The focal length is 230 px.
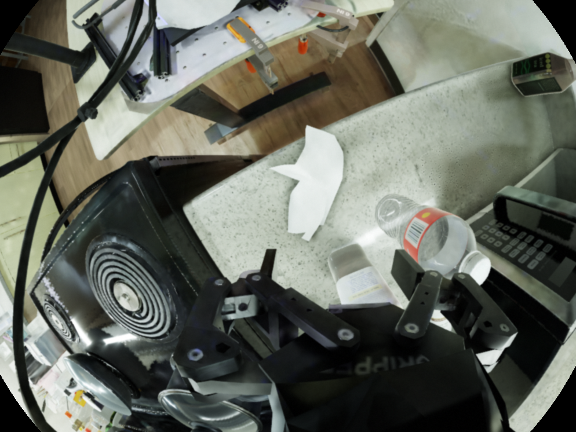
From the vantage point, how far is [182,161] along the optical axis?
0.395m

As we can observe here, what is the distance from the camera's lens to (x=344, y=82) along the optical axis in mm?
1022

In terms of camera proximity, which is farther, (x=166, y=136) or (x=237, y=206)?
(x=166, y=136)

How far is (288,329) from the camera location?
95 millimetres

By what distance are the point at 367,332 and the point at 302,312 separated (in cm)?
2.7

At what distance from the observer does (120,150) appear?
1.124 meters

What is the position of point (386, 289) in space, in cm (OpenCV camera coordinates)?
(10.1, 7.5, 20.9)

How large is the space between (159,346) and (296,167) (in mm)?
428

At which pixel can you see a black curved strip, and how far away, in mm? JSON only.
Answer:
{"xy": [48, 242], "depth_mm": 379}

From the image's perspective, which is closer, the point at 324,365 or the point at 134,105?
the point at 324,365

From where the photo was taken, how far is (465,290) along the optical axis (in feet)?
0.297

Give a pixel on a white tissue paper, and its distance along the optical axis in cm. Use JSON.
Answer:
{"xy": [325, 171], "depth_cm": 29.7}

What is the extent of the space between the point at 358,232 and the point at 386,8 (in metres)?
0.427

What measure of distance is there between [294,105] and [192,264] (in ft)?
3.325

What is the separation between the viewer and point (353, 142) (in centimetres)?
29.7

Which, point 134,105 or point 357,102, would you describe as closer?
point 134,105

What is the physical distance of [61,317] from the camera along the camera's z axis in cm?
35.1

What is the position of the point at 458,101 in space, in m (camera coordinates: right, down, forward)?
(0.290, -0.194, 0.270)

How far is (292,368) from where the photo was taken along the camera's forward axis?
6.3cm
